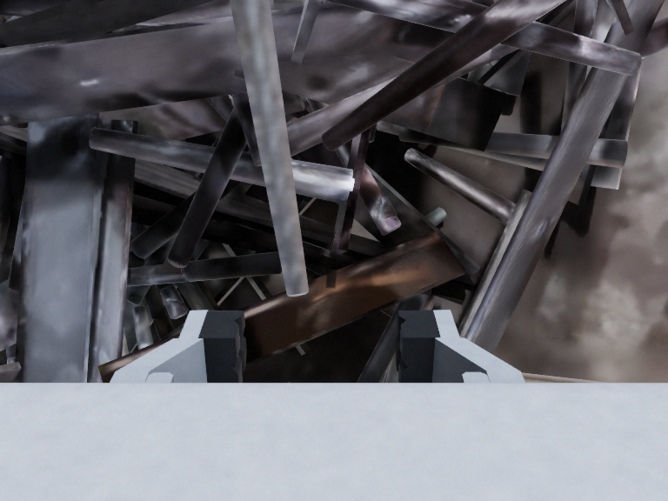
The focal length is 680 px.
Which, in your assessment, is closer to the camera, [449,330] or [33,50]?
[449,330]

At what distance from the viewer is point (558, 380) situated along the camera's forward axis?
46.2 centimetres

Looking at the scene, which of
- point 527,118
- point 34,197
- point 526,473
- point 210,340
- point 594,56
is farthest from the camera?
point 527,118

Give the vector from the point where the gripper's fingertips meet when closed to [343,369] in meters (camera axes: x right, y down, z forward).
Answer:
(0.011, 0.075, 0.363)

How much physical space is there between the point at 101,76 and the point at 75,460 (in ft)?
0.959

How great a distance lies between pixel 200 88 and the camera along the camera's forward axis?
0.379 metres

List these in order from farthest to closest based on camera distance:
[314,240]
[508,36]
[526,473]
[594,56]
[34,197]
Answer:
1. [314,240]
2. [34,197]
3. [594,56]
4. [508,36]
5. [526,473]

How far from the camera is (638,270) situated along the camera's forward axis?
49.9 cm

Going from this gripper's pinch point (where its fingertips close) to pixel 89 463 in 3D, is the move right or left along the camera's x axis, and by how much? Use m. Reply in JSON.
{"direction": "left", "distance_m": 0.039}

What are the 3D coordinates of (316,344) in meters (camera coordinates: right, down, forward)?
(-0.015, 0.077, 0.560)

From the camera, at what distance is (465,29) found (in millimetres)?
321

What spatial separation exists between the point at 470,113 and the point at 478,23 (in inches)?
3.18

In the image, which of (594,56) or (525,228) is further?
(525,228)

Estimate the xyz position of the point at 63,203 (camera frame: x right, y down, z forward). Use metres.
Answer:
(-0.165, -0.029, 0.416)

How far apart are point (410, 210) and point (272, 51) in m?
0.195

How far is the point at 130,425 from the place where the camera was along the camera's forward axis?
0.126 metres

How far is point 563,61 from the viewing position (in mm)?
493

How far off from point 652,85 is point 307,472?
45.9 cm

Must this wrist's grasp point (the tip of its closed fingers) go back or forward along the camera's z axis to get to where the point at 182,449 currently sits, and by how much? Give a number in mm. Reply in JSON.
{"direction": "back", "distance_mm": 72}

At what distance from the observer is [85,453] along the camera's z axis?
120mm

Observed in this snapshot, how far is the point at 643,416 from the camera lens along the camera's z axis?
12.8 cm

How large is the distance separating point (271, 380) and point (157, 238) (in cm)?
18.4

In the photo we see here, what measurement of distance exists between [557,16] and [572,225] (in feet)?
0.492

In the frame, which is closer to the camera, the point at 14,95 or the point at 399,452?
the point at 399,452

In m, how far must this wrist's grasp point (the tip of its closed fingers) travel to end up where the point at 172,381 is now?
0.052

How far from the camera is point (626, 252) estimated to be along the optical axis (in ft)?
1.638

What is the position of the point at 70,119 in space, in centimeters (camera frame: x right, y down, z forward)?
(-16.0, -8.0, 41.3)
